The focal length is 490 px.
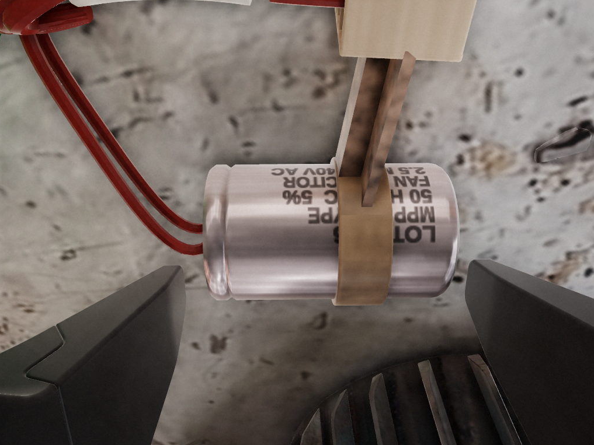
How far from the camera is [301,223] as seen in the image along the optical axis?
9.2 cm

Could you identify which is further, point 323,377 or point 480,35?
point 323,377

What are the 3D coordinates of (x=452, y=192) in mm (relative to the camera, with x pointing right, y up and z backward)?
(30, 6, -95)

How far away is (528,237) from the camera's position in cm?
12.7

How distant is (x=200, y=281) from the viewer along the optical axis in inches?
5.23

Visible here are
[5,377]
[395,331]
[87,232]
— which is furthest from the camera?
[395,331]

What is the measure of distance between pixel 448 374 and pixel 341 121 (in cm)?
8.3

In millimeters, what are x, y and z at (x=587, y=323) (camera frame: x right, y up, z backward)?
(43, -15, -73)

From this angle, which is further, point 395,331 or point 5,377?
point 395,331

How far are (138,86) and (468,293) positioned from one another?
0.278 feet

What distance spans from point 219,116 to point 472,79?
54mm

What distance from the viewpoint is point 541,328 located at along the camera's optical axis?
0.273 feet

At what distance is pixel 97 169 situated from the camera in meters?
0.11

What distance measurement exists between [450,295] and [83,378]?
102 mm

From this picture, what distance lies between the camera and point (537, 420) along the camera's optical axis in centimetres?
8.6

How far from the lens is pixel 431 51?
0.07 m

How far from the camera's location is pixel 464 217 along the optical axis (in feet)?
0.40

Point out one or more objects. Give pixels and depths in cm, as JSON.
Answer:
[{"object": "electrical component", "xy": [370, 248], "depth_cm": 9.1}]
